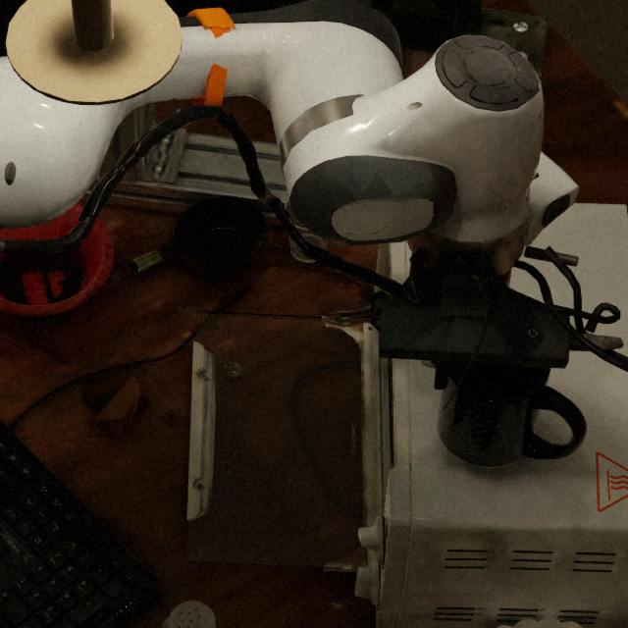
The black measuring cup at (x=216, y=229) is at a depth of 209 cm.
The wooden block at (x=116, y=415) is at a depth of 192 cm.
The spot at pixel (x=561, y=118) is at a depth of 220 cm.
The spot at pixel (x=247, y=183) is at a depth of 208 cm.
